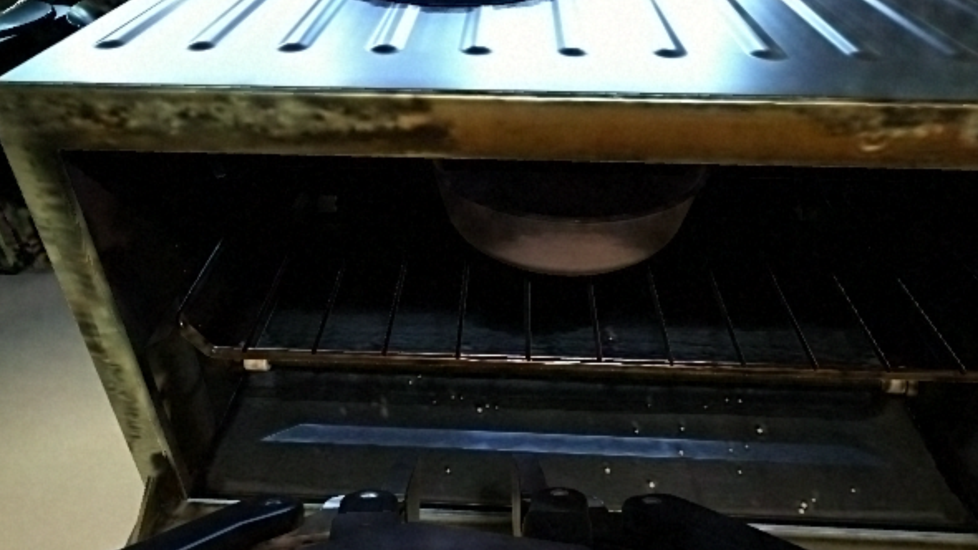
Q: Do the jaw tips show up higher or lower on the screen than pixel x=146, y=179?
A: lower
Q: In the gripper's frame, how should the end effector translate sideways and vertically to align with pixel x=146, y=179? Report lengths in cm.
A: 11.7 centimetres to the left, then 9.3 centimetres up
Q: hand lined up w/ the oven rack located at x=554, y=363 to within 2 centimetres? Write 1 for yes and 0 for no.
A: 0
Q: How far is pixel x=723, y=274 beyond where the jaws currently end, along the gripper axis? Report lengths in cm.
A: approx. 23.2 centimetres
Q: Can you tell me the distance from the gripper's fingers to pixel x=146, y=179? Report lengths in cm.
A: approx. 16.0 centimetres
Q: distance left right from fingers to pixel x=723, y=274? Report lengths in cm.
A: 15.1 centimetres to the right
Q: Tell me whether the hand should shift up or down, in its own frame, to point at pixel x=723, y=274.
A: up
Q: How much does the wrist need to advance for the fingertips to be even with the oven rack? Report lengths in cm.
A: approx. 5.5 centimetres
